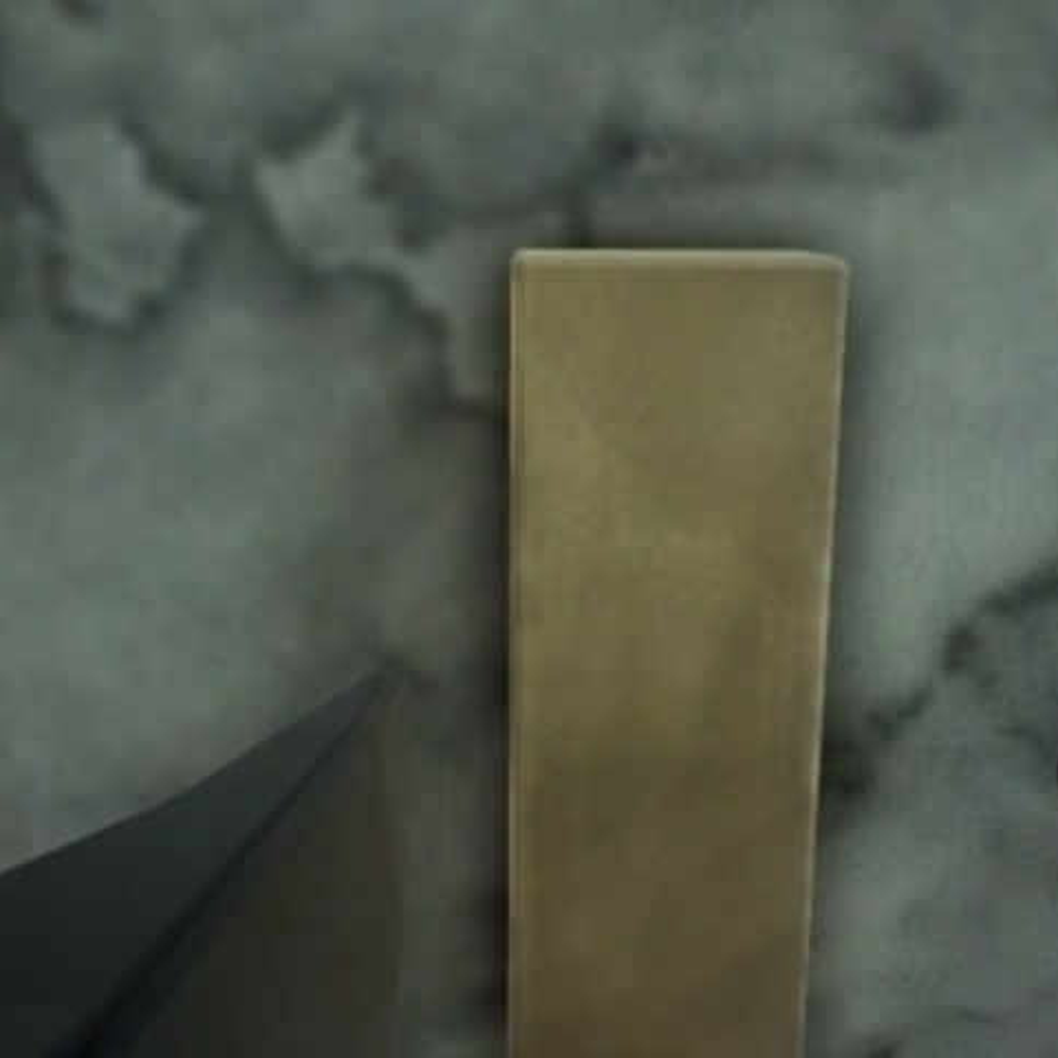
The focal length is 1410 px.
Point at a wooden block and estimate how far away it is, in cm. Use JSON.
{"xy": [715, 616], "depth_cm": 11.0}
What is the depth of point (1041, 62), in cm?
11.5
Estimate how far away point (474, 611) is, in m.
0.125
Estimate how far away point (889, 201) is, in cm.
11.8
